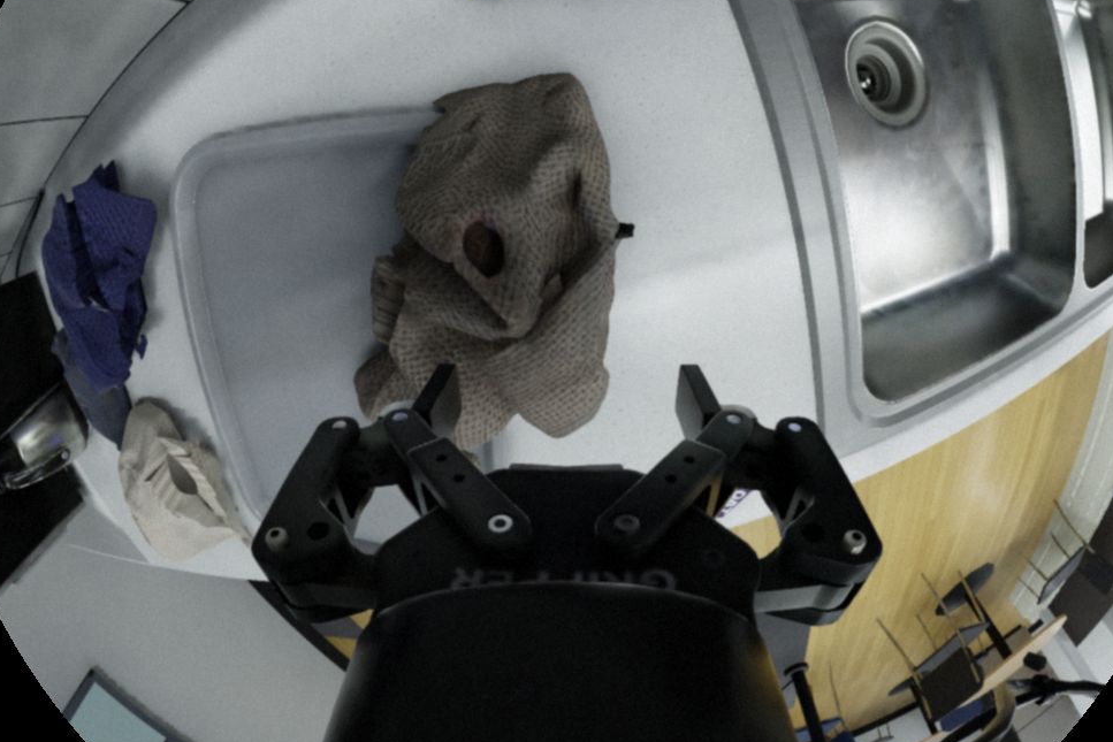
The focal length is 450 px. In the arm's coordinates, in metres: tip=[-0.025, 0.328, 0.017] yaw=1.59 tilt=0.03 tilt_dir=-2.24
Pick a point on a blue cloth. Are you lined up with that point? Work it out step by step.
Blue cloth: at (81, 255)
Spot straight below the gripper: (571, 328)
Error right in the picture ≈ -0.416 m
Error up in the picture ≈ 0.061 m
Picture right, in the arm's axes = (cos(yaw), sin(yaw)) = (cos(1.59), sin(1.59)) = (-0.019, 1.000)
Picture up, in the arm's axes = (-sin(yaw), cos(yaw)) = (-1.000, -0.019)
Move = error right × picture right + error up × picture up = -0.416 × (-0.019, 1.000) + 0.061 × (-1.000, -0.019) = (-0.053, -0.417) m
Target = tip + move = (-0.025, 0.328) + (-0.053, -0.417) = (-0.078, -0.089) m
Distance to move = √((-0.053)² + (-0.417)²) = 0.420 m
Lined up (within 0.02 m)? 0.420 ≥ 0.02, so no
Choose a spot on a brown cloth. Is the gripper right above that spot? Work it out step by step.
Brown cloth: at (524, 150)
Spot straight below the gripper: (571, 328)
Error right in the picture ≈ -0.026 m
Error up in the picture ≈ 0.091 m
Picture right, in the arm's axes = (cos(yaw), sin(yaw)) = (cos(1.59), sin(1.59)) = (-0.019, 1.000)
Picture up, in the arm's axes = (-sin(yaw), cos(yaw)) = (-1.000, -0.019)
Move = error right × picture right + error up × picture up = -0.026 × (-0.019, 1.000) + 0.091 × (-1.000, -0.019) = (-0.091, -0.028) m
Target = tip + move = (-0.025, 0.328) + (-0.091, -0.028) = (-0.116, 0.300) m
Distance to move = √((-0.091)² + (-0.028)²) = 0.095 m
Lined up (within 0.02 m)? 0.095 ≥ 0.02, so no
